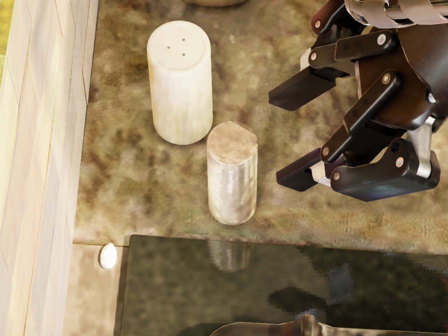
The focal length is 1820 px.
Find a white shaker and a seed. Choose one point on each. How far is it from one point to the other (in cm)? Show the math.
White shaker: pixel (173, 74), depth ≈ 106.9 cm
Seed: pixel (106, 263), depth ≈ 110.5 cm
Difference in the image plane ≈ 12.1 cm
Depth difference = 110.5 − 106.9 = 3.6 cm
Distance = √(difference in the image plane² + depth difference²) = √(12.1² + 3.6²) = 12.6 cm
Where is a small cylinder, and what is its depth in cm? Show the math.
Location: (241, 189)
Edge pixels: (207, 173), (257, 173)
Apparent span = 257 − 207 = 50 px
Physical span ≈ 3.0 cm
Distance from the camera = focal length × physical span / apparent span = 1820 × 3.0 / 50 = 109.2 cm
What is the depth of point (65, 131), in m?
1.046
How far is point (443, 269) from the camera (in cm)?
110.1
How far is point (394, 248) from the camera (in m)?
1.112
